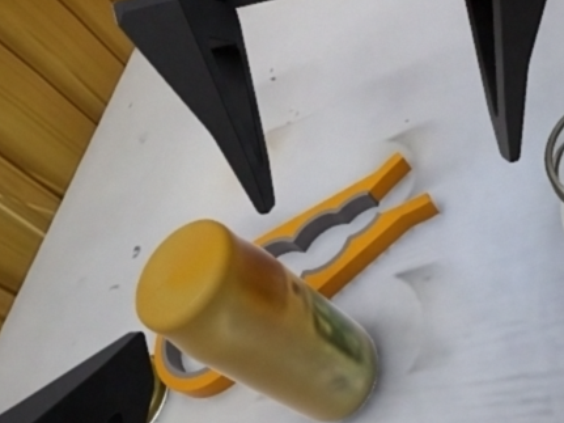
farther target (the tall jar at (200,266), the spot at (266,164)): The tall jar at (200,266).
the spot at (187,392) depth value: 389 mm.
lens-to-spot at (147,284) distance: 260 mm.
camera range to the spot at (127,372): 112 mm.
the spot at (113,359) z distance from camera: 106 mm.
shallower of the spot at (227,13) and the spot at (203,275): The spot at (227,13).
